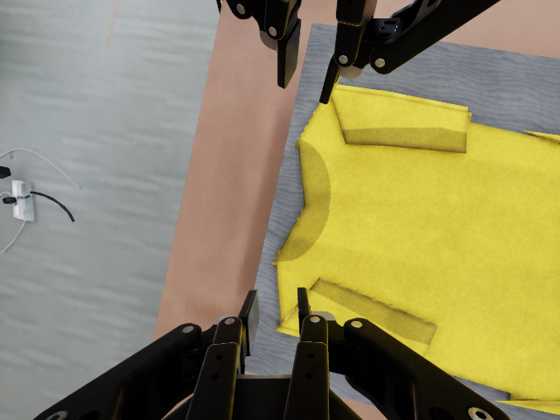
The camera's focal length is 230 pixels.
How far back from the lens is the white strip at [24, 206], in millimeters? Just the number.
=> 1113
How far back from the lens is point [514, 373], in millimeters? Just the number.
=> 205
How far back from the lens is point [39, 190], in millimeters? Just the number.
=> 1155
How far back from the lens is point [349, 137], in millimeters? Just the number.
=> 224
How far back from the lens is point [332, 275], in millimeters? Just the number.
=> 221
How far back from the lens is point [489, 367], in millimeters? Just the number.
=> 207
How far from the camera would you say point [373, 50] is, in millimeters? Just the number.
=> 116
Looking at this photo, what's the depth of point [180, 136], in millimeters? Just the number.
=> 1123
